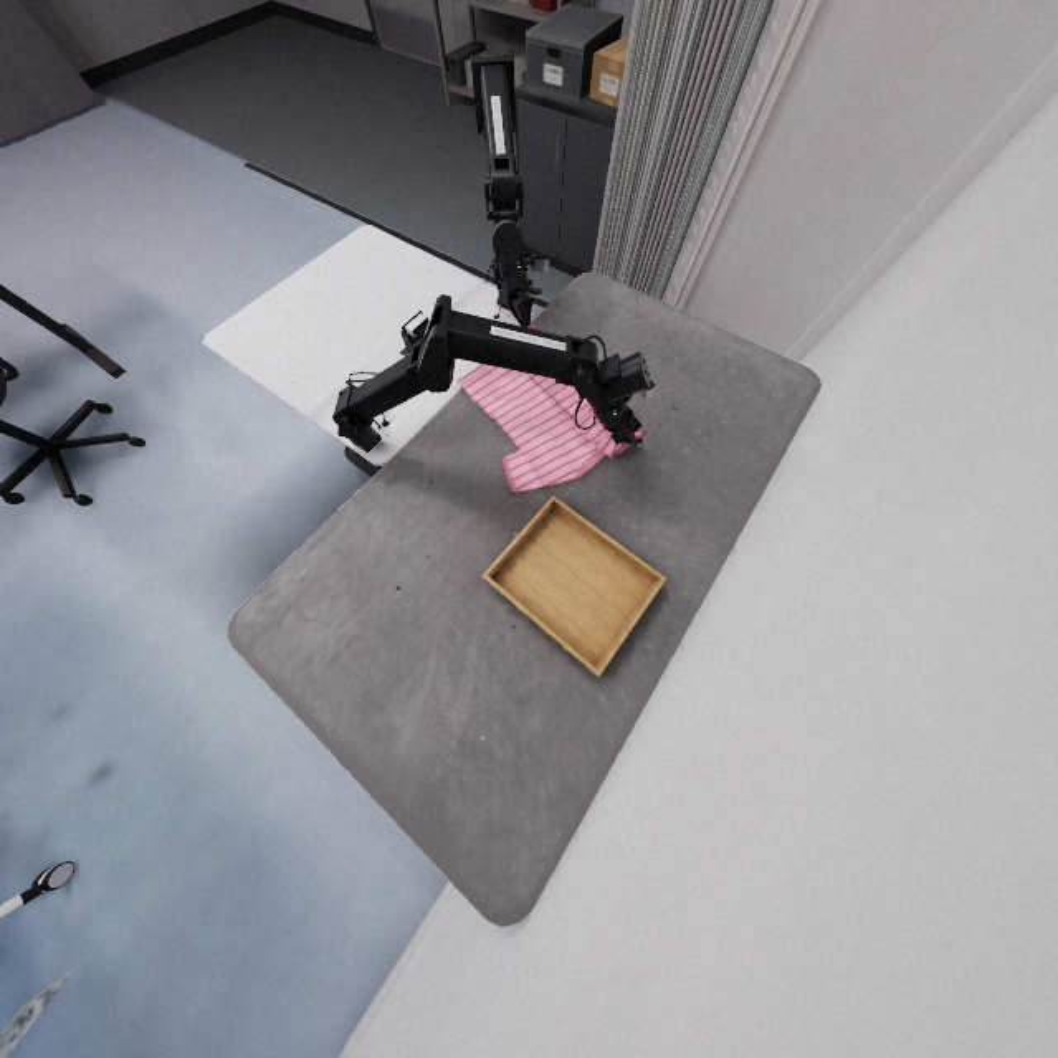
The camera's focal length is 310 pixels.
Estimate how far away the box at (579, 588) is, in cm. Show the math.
Physical size: about 28.9 cm
Endpoints: (513, 540), (632, 627)
Size in the image = sqrt((632 - 513)^2 + (627 - 540)^2) = 147 px
Distance from the camera = focal length * physical size / size in the image = 310 * 28.9 / 147 = 60.9 cm
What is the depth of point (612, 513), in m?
0.709
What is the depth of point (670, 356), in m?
0.866
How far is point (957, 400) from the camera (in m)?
0.360
